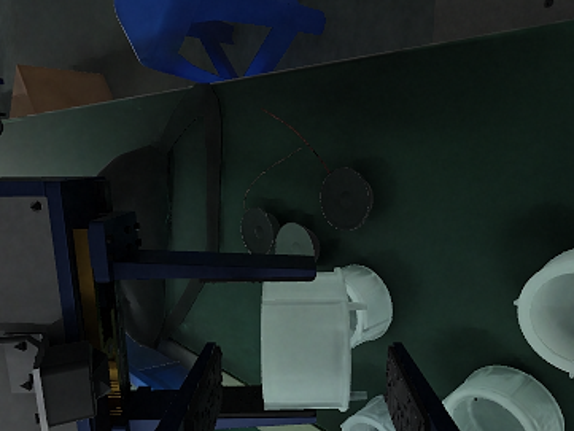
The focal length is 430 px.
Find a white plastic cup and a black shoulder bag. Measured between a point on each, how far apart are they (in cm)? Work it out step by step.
White plastic cup: at (307, 333), depth ≈ 17.8 cm
Black shoulder bag: at (142, 191), depth ≈ 56.3 cm
Offset in the image plane ≈ 23.4 cm
Depth offset = 56.3 - 17.8 = 38.5 cm
Straight-line distance = sqrt(offset in the image plane^2 + depth offset^2) = sqrt(23.4^2 + 38.5^2) = 45.1 cm
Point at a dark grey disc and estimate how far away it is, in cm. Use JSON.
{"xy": [344, 188], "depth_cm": 35.5}
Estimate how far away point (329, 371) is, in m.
0.178
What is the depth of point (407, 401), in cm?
13.9
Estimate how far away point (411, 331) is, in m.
0.351
